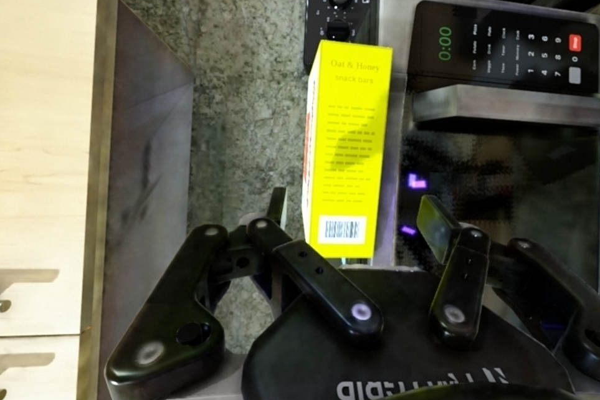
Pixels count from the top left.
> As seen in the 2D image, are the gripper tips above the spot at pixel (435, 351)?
Yes.
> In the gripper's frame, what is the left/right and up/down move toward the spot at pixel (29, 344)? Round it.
0.34 meters to the left, 0.21 meters down.
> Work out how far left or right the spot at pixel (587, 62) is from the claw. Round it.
0.23 meters to the right.
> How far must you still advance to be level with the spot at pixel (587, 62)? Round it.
0.11 meters.
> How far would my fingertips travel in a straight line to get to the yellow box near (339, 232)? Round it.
0.04 meters.
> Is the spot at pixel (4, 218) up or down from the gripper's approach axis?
Down.
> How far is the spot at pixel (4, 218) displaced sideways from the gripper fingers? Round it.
0.36 meters to the left.
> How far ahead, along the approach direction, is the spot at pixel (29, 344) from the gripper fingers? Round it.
0.07 meters.
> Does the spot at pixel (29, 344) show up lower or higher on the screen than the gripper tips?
Lower.
